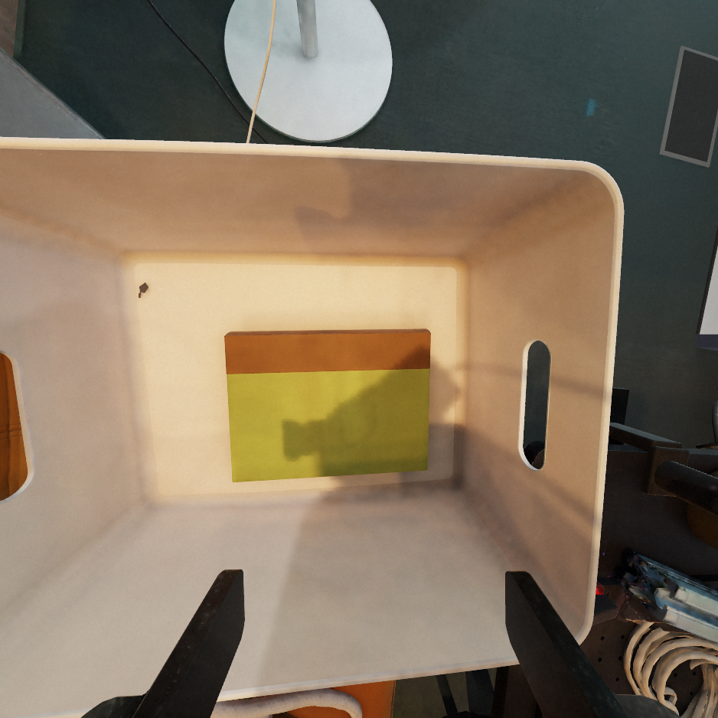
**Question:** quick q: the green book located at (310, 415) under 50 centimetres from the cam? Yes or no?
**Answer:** yes

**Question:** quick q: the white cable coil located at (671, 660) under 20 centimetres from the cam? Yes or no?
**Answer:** no

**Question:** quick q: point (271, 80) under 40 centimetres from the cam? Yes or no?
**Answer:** no

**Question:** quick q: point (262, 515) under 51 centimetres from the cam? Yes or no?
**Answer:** yes

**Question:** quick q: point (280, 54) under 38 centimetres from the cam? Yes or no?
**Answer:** no

